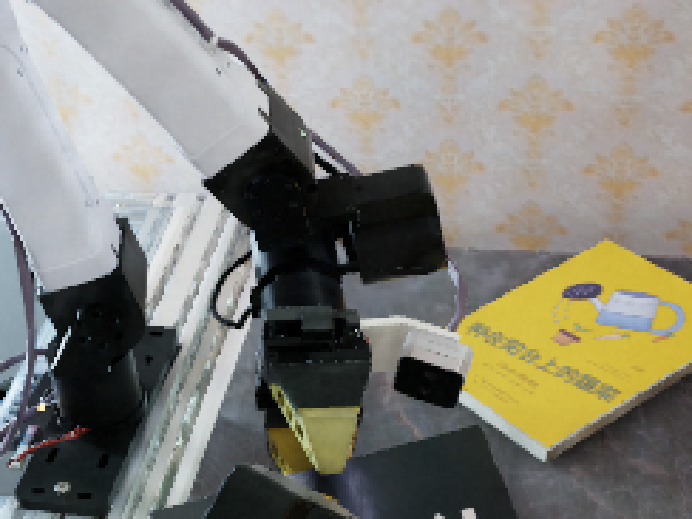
| distance between the yellow book at pixel x=628, y=350 and pixel x=83, y=441 (mm) | 399 |
| pixel x=548, y=109 minus pixel x=83, y=441 depth (mm) | 188 |
| farthest of the yellow book at pixel x=628, y=350 and pixel x=180, y=97 | yellow book at pixel x=628, y=350 |
| lens-to-pixel x=520, y=409 distance (mm) | 884 |
